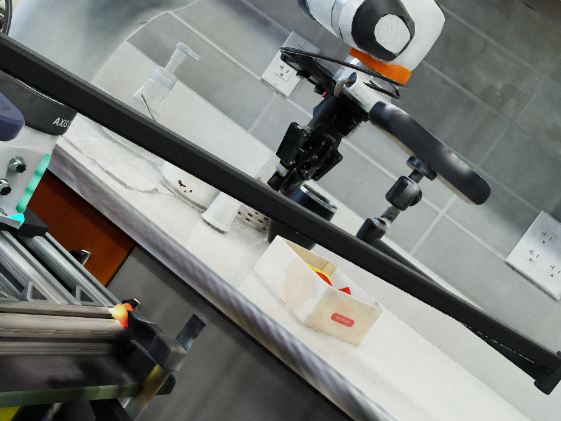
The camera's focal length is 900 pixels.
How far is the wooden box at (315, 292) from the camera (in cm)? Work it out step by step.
True size ≈ 18.5 cm
Edges: (263, 253), (368, 331)
Apparent size = √((368 - 263)² + (331 - 253)²) = 131 px
Distance = focal length × true size / apparent size = 900 × 18.5 / 131 = 127.1 cm
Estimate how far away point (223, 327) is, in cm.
115.5
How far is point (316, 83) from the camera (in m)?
1.41
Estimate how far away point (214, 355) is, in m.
1.16
